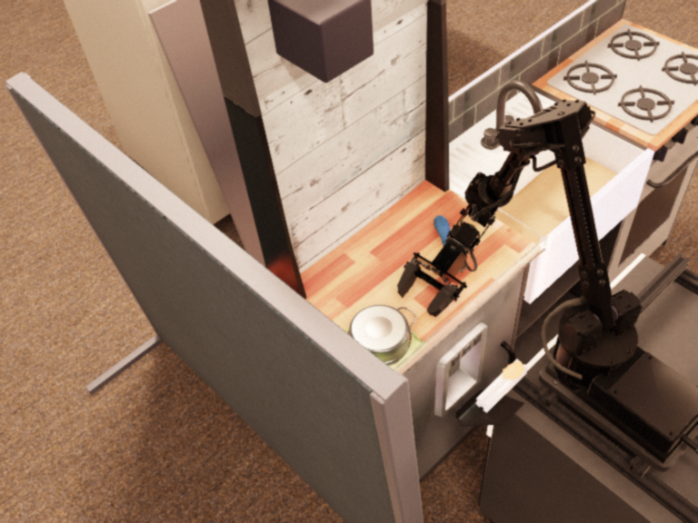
As seen in the photo, which lies farther from the camera: the spot at (14, 439) or the spot at (4, 177)?
spot at (4, 177)

what is distance of the spot at (10, 217) to the camera
I need it in cm.
208

What's the z-distance of the spot at (304, 505) from the camera (cm)?
147

Distance of the spot at (197, 201) from the lens (cm)?
191

Find the depth of the spot at (652, 201). I need it in cm.
155

What's the range from the camera to the spot at (466, 519) (cm)?
143

